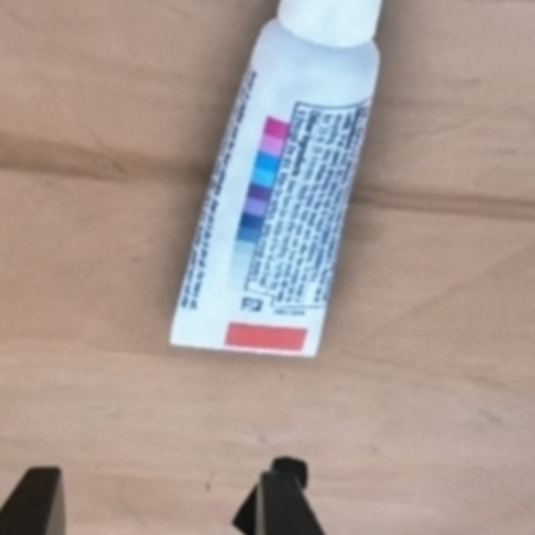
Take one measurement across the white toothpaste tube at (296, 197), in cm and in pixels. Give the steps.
True size ≈ 2.7 cm
Opposite edges: (212, 177), (345, 209)
Apparent size = √((345 − 212)² + (209 − 177)²) = 137 px
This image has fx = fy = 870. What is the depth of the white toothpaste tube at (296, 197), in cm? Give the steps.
Depth = focal length × true size / apparent size = 870 × 2.7 / 137 = 17.1 cm
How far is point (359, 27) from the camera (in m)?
0.14
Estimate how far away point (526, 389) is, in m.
0.21
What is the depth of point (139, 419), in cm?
22.6
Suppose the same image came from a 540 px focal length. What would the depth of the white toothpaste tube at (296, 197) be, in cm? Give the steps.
Depth = focal length × true size / apparent size = 540 × 2.7 / 137 = 10.6 cm
